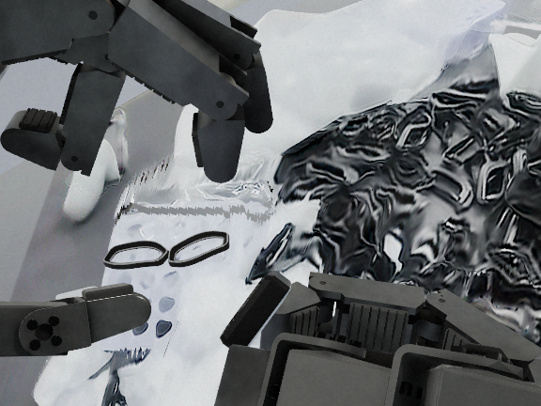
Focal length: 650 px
how far away is pixel <381, 291> from the camera in this shot
In millimeters, please. 278
How much greater is the camera distance to pixel <407, 90> than to pixel <501, 287> (millimeters)? 249
How far from the camera would you say pixel <349, 54> is (millimeters)? 863
Camera-to-pixel <339, 348> range (millimeters)? 170
What's the camera's distance to pixel <7, 130> (millimeters)? 296
In this photo, does pixel <125, 67> lie less than 400 mm from the point the shot was taken from? yes
How far is it from pixel <349, 54> over to pixel <7, 130> (millimeters)? 632
